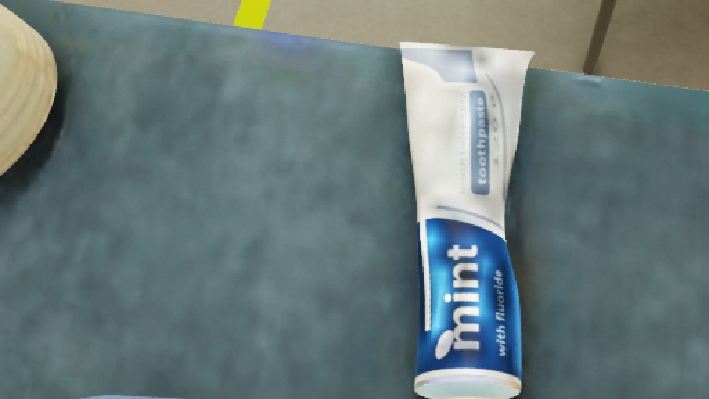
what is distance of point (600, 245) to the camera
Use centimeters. Point (600, 245) lies at roughly 29.9cm from the camera.
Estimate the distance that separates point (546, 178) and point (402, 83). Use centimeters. A string stretched from point (546, 178) to point (402, 83) would measure 7.5cm.
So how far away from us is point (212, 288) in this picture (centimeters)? Point (212, 288) sits 31.0cm from the camera.
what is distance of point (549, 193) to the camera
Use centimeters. Point (549, 193) is at a depth of 31.0cm.
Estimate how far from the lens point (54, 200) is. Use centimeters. The depth of point (54, 200) is 33.4cm.
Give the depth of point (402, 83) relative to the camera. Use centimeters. The camera is separated from point (402, 83) by 33.7cm.
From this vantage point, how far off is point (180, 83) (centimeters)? The range from the camera to point (180, 83) is 35.1cm.
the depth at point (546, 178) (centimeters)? Measured from the camera, point (546, 178) is 31.2cm away.
